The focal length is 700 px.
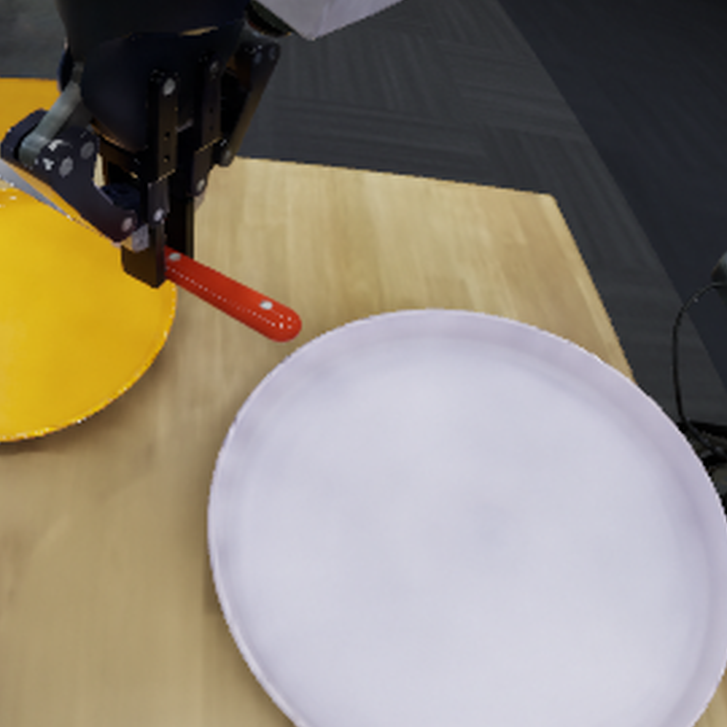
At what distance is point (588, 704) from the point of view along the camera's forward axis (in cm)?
25.8

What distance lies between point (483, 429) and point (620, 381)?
0.084 m

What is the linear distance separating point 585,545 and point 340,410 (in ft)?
0.434

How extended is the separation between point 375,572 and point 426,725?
6.8 cm

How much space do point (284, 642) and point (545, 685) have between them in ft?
0.352

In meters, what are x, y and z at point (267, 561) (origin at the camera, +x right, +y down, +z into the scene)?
(-0.038, 0.080, 0.274)

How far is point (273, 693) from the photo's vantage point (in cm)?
22.4

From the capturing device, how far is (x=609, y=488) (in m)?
0.332

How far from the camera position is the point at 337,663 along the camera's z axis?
0.829 ft

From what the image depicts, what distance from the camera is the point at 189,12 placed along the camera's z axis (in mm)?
184

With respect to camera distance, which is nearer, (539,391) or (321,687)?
(321,687)

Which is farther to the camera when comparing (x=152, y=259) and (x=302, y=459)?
(x=302, y=459)

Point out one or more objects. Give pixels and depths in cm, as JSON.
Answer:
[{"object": "white plate", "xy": [472, 658], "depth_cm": 26.4}, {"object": "table knife", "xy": [230, 292], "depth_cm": 28.6}]

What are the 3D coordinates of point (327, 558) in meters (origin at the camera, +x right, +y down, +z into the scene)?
(-0.015, 0.081, 0.281)

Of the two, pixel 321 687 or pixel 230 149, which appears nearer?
pixel 321 687

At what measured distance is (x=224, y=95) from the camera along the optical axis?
28.2 cm

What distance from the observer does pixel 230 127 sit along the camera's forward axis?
0.277 metres

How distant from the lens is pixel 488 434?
0.339 meters
